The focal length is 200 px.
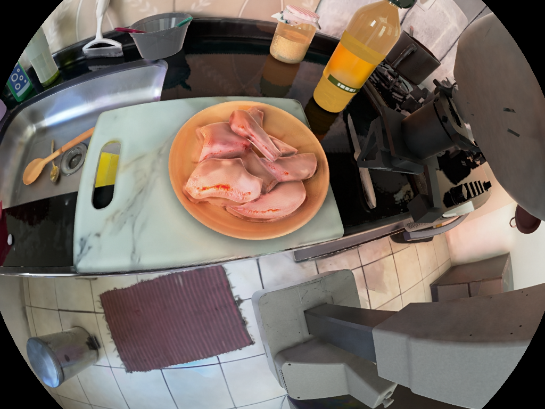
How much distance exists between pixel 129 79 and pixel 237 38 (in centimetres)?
29.0

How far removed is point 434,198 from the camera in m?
0.17

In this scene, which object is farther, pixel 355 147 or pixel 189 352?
pixel 189 352

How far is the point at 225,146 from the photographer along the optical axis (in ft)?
0.69

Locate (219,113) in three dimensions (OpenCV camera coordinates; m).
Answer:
(-0.072, -0.124, 0.249)

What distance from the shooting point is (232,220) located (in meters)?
0.20

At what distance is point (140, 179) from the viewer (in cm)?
20.5

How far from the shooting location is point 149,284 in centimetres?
86.1

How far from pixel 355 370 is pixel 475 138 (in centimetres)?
74.5

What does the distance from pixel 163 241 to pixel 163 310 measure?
36.81 inches

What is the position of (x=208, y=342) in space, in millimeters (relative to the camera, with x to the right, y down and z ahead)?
(-331, 711, 838)

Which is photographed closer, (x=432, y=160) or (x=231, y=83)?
(x=432, y=160)

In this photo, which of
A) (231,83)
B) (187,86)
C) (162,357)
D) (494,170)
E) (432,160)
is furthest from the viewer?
(162,357)

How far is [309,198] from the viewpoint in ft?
0.78

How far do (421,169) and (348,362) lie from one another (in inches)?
27.40

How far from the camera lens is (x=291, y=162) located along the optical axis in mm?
230

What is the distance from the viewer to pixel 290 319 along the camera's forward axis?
77.0 cm
